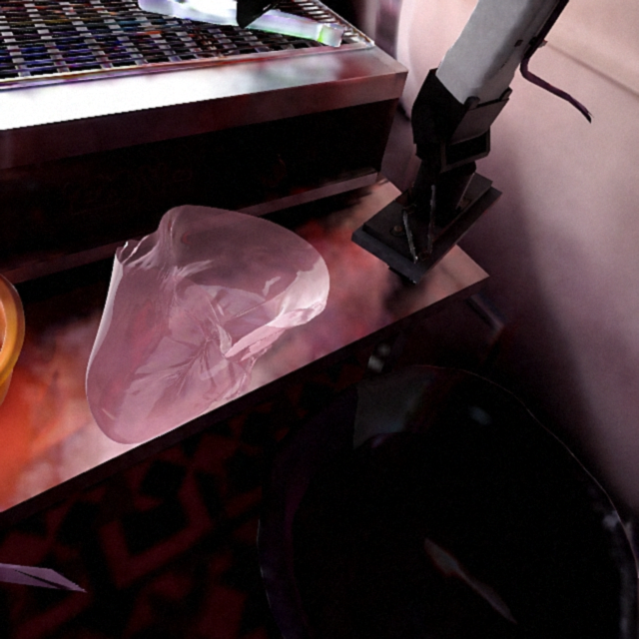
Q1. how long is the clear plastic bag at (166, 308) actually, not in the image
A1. 28.3 cm

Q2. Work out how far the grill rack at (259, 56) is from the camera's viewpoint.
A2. 54.8 cm

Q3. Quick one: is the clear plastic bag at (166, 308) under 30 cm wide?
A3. Yes

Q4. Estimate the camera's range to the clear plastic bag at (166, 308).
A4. 40.2 cm

